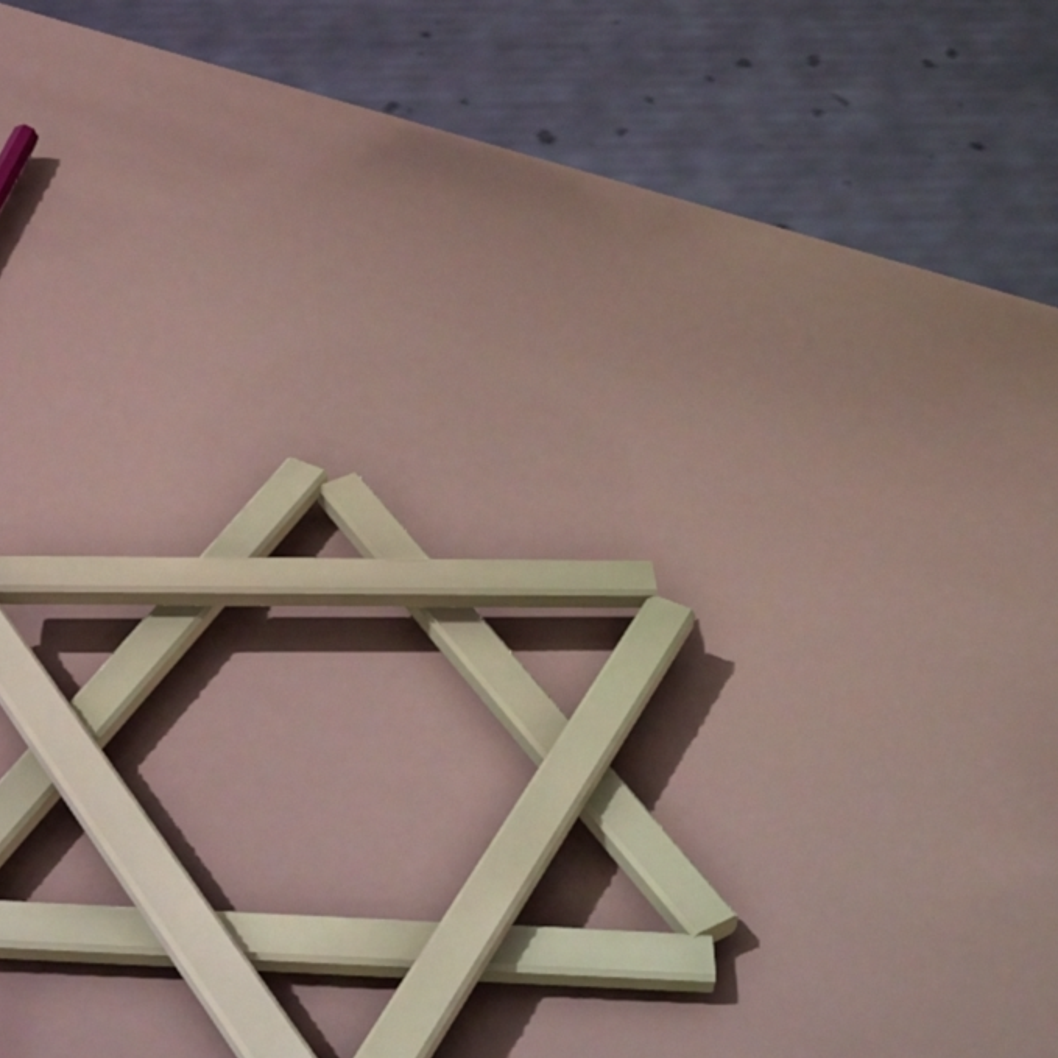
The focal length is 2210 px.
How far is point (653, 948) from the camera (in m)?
0.184
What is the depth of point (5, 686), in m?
0.197
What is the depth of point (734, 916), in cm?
18.7
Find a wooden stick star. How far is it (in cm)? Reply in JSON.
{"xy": [98, 931], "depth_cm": 18.3}
